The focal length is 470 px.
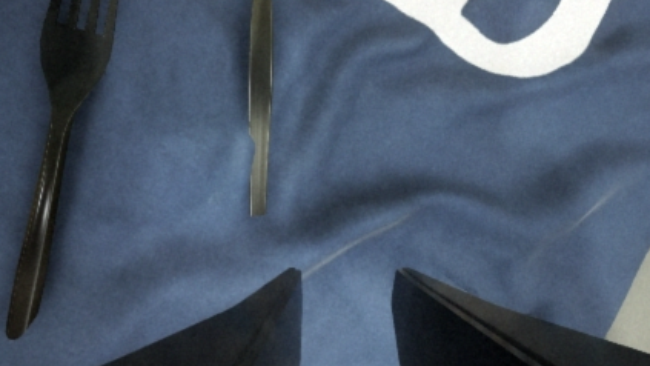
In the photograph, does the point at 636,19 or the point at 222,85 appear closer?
the point at 222,85

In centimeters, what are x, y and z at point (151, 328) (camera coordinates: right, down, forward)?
(-6.9, 5.7, 18.6)

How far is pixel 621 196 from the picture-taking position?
27.1 cm

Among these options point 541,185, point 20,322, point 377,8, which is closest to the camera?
point 20,322

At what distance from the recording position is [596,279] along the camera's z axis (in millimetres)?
274

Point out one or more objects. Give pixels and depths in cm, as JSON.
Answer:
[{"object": "black plastic utensil", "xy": [266, 69], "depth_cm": 18.8}, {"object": "black plastic fork", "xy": [77, 74], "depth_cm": 17.1}]

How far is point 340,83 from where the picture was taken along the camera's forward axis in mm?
205

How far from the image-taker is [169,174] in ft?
0.626

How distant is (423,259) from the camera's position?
0.766 ft

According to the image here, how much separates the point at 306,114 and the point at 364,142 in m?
0.031

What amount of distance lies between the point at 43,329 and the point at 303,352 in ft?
0.348

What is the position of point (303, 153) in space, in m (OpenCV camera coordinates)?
(-0.009, -0.013, 0.204)

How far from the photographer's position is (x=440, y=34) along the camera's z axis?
22.3 cm

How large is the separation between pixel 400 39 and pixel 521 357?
189 mm

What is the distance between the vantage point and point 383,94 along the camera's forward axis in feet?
0.709

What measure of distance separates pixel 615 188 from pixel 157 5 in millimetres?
249

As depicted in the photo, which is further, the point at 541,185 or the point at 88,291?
the point at 541,185

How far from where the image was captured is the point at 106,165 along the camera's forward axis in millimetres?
184
